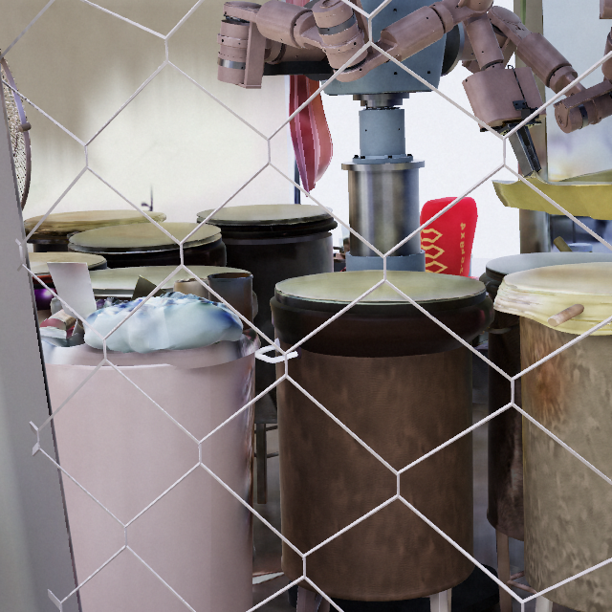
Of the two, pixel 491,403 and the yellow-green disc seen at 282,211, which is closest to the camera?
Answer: pixel 491,403
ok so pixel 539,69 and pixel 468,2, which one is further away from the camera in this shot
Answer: pixel 539,69
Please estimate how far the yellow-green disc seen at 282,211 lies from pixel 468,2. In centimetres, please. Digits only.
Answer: 151
